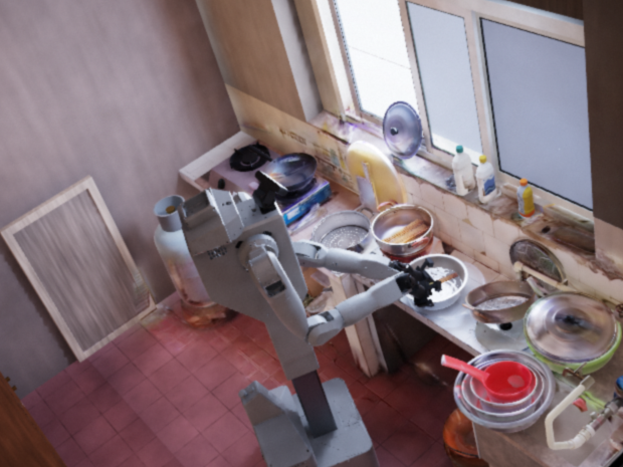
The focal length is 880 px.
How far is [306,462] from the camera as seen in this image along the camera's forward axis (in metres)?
4.024

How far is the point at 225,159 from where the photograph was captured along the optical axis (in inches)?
208.65

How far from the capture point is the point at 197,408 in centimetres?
487.8

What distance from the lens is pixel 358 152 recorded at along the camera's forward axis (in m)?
4.387

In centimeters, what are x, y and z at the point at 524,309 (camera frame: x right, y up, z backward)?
(88.0, -31.6, -364.5)

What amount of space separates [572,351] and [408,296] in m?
0.818

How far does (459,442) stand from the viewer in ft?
12.951

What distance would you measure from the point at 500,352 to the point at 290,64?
1.889 m

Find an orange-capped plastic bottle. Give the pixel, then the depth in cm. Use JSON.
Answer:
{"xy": [527, 210], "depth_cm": 368.7}

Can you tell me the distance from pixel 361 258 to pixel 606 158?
1.216 metres

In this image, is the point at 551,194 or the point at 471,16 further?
the point at 551,194

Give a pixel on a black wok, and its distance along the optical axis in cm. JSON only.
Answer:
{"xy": [298, 167], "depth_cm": 475.7}

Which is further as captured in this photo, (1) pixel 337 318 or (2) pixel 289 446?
(2) pixel 289 446

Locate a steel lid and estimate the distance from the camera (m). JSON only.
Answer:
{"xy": [566, 312], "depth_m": 3.420}

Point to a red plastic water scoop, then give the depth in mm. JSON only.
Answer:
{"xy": [500, 388], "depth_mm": 3437}

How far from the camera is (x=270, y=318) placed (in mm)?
3667

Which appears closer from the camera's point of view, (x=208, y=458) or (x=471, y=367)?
(x=471, y=367)

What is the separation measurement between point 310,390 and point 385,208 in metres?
1.029

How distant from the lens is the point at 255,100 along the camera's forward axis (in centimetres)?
507.7

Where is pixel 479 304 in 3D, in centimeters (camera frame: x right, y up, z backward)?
(74.3, -31.5, -388.2)

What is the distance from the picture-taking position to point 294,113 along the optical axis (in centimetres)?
477.0
